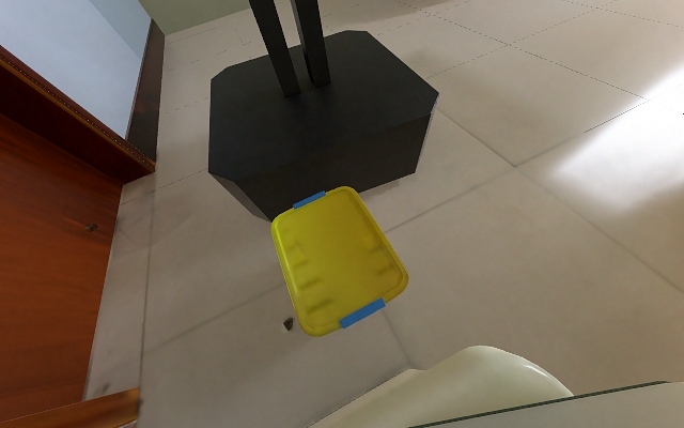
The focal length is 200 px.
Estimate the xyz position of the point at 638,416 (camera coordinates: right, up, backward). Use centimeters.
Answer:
(12.7, -8.7, -8.5)

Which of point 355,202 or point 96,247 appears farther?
point 96,247

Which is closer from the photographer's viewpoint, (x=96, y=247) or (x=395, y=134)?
(x=395, y=134)

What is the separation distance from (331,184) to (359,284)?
291 mm

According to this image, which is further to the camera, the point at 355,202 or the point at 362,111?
the point at 362,111

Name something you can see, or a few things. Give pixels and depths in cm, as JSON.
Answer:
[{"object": "yellow-lidded box", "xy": [368, 310], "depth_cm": 34.1}]

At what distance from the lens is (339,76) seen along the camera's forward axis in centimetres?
60.8

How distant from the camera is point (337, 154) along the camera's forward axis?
47.6 cm

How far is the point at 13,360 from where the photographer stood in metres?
0.409

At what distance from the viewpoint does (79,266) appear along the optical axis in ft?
1.905

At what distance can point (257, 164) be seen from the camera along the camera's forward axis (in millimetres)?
460

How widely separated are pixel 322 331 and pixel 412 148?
489 millimetres

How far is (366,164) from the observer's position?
53.7 centimetres

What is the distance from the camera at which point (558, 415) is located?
98 mm

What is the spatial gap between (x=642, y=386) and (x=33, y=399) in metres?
0.909

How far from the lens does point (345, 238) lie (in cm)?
42.2

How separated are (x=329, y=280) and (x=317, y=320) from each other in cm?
7.0

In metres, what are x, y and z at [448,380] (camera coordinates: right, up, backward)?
(0.070, -0.110, -0.131)
